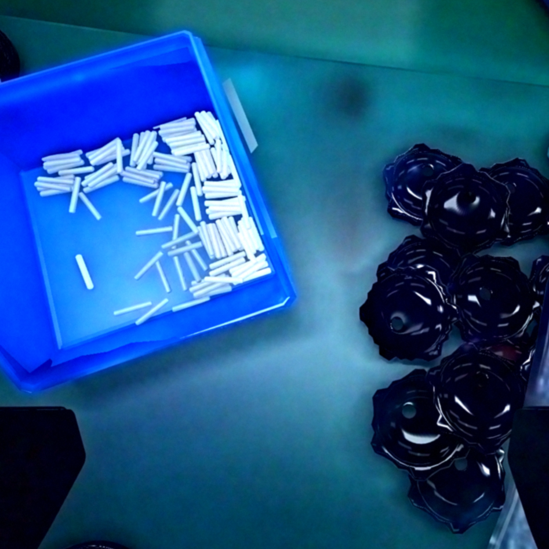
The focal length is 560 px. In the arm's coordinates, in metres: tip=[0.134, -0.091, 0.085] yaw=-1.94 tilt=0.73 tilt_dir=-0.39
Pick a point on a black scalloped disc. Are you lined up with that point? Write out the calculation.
Black scalloped disc: pixel (457, 225)
Where the gripper would land if lowered vertically: (322, 413)
Offset right in the image ≈ 0.066 m
Offset up in the image ≈ 0.088 m
Image right, in the arm's axes = (cos(yaw), sin(yaw)) = (cos(-1.94), sin(-1.94)) = (-0.361, -0.933)
Image up, in the arm's axes = (-sin(yaw), cos(yaw)) = (0.933, -0.361)
Move = offset right · image right + offset up · image up = 0.066 · (-0.361, -0.933) + 0.088 · (0.933, -0.361) = (0.058, -0.093) m
Target = tip + move = (0.134, -0.091) + (0.058, -0.093) = (0.192, -0.184) m
Length of the move = √(0.058² + (-0.093)²) = 0.110 m
Lined up (within 0.02 m)? 0.110 ≥ 0.02, so no
